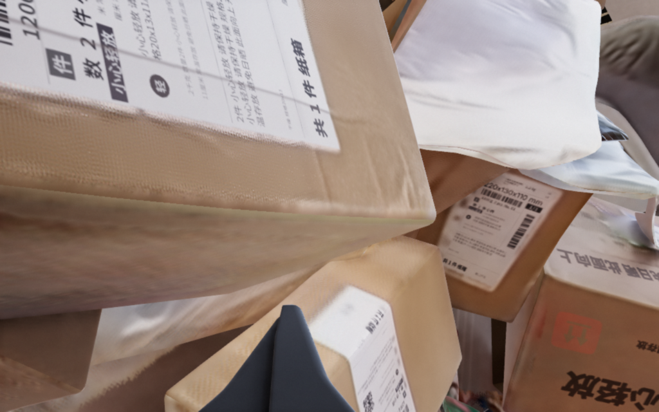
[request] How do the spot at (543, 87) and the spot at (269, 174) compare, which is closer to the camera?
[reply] the spot at (269, 174)
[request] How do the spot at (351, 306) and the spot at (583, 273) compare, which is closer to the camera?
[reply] the spot at (351, 306)
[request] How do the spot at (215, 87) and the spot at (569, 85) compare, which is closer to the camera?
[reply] the spot at (215, 87)
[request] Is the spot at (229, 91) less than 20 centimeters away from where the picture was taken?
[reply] yes
